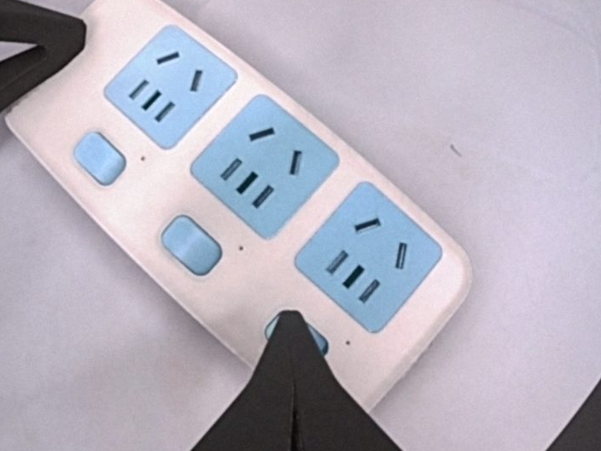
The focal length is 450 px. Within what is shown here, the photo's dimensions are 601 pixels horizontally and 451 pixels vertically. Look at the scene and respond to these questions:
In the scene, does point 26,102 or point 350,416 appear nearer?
point 350,416

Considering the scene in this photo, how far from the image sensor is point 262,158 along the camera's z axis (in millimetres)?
132

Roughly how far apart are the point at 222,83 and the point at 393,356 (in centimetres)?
9.9

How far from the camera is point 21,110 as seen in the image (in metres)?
0.13

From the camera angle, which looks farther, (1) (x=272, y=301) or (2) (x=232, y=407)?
(1) (x=272, y=301)

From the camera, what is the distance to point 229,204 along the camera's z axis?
0.13 meters

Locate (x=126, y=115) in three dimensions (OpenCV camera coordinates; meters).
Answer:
(-0.055, -0.035, 0.132)

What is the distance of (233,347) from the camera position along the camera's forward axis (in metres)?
0.13

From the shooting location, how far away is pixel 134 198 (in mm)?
130

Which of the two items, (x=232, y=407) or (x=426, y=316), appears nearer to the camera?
(x=232, y=407)

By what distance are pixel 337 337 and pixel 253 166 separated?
0.184 ft

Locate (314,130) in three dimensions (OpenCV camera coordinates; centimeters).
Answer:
(0.4, -2.9, 13.4)

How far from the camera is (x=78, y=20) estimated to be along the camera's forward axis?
126mm

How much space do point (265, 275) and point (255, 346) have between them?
0.069 feet

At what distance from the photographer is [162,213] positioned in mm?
129

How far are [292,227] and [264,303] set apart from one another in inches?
0.93

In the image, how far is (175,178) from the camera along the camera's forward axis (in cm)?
13.1
